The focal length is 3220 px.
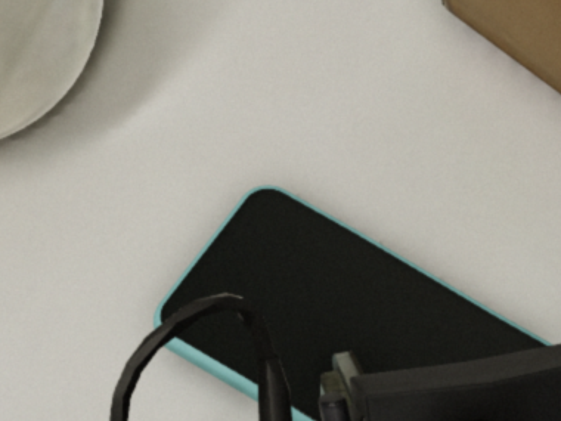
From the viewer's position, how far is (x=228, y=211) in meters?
1.109

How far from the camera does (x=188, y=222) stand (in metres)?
1.108

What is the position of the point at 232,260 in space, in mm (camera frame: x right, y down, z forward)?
(-16, 17, 1086)

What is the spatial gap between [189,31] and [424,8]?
0.084 metres

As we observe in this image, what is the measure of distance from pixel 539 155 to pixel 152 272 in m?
0.139

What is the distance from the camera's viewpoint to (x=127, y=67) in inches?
45.10

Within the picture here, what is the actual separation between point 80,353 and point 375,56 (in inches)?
6.01

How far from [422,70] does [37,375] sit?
17.5cm

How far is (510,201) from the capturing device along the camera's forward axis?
1.100 metres

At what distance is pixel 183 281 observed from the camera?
1.084m

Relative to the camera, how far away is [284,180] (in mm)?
1113

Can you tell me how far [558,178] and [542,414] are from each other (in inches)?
10.00

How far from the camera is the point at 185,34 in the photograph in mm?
1150

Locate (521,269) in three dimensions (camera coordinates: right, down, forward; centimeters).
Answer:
(8.1, 2.0, 108.5)

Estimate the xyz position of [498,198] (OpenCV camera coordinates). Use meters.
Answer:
(0.074, -0.004, 1.101)

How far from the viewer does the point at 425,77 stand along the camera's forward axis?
3.709 feet

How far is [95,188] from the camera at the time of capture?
3.673 ft
